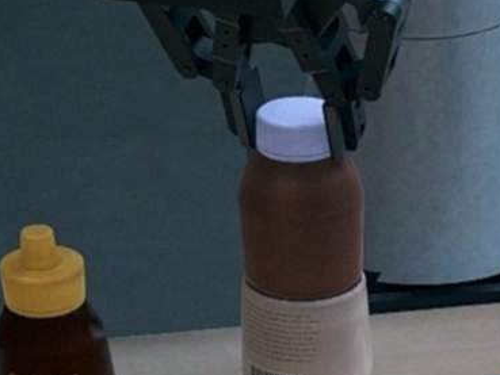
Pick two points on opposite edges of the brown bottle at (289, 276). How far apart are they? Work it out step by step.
True span ≈ 6.1 cm
Opposite edges: (242, 278), (364, 275)
Apparent span = sqrt((364 - 242)^2 + (278 - 275)^2) = 122 px
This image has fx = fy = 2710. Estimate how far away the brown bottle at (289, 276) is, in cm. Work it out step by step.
Depth = focal length * true span / apparent span = 2710 * 6.1 / 122 = 135.5 cm
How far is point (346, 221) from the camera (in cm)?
131.7
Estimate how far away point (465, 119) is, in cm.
148.3
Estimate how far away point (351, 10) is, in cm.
147.3
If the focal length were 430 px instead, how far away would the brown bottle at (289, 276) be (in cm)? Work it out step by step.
Depth = focal length * true span / apparent span = 430 * 6.1 / 122 = 21.5 cm
